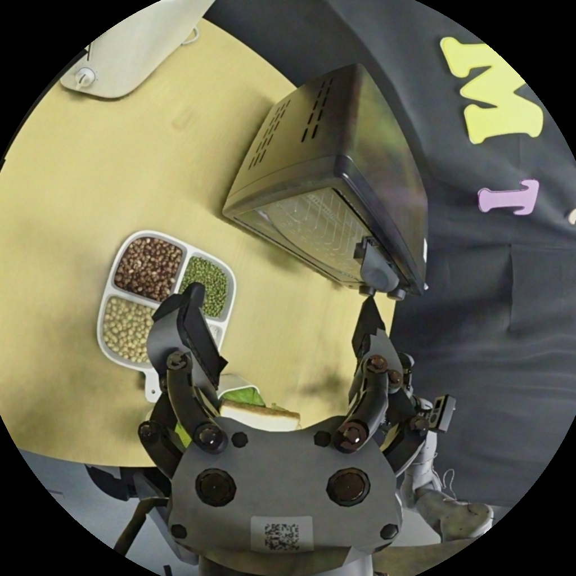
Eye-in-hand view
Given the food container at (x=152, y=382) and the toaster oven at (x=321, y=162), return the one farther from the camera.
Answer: The food container
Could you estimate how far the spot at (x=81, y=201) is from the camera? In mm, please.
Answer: About 149 millimetres
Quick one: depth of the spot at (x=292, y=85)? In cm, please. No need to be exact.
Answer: About 35 centimetres
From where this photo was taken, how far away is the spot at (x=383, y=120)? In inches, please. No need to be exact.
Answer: About 8 inches
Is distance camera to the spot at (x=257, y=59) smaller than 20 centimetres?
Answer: No
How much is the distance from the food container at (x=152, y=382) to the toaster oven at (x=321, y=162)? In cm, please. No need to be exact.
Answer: About 28 centimetres
